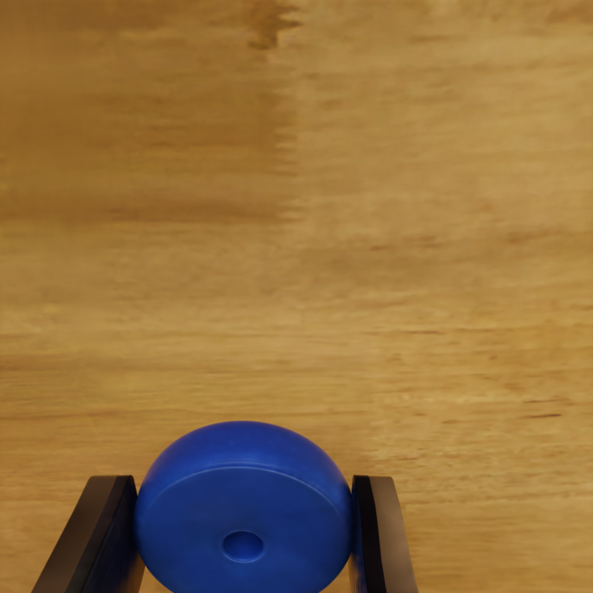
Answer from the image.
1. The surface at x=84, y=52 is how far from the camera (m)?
~0.124 meters
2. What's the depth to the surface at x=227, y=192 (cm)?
~13.9 centimeters
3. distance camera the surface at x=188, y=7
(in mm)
~120 millimeters
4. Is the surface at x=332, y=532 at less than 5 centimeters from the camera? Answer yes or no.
No
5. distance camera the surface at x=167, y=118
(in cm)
~13.1 centimeters
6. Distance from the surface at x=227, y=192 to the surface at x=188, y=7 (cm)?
~4.5 centimeters
